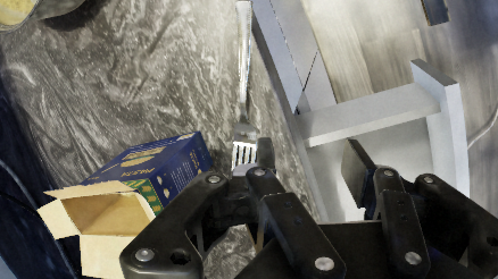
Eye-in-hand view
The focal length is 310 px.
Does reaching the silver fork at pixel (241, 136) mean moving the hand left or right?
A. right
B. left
B. left
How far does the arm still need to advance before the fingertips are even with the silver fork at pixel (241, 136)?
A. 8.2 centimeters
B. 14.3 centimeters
B. 14.3 centimeters
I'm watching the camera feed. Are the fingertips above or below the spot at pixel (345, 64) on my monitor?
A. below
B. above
A. below
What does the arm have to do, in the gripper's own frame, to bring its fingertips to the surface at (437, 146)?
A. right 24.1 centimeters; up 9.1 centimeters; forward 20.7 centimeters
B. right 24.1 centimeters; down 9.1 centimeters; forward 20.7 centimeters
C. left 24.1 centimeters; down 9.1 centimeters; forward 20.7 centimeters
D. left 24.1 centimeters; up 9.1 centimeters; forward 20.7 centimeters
B. right 24.1 centimeters; down 9.1 centimeters; forward 20.7 centimeters
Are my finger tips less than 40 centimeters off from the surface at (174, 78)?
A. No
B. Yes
B. Yes
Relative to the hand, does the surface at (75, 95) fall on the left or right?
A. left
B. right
A. left
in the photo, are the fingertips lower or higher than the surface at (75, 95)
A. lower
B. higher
A. lower
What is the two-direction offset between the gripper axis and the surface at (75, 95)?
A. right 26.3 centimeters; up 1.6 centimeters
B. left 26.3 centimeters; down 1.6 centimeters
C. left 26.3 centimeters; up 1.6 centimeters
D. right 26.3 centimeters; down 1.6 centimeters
B. left 26.3 centimeters; down 1.6 centimeters
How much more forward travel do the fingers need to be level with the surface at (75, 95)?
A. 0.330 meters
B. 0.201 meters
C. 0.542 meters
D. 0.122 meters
B. 0.201 meters
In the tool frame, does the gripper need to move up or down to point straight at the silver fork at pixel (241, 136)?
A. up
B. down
B. down
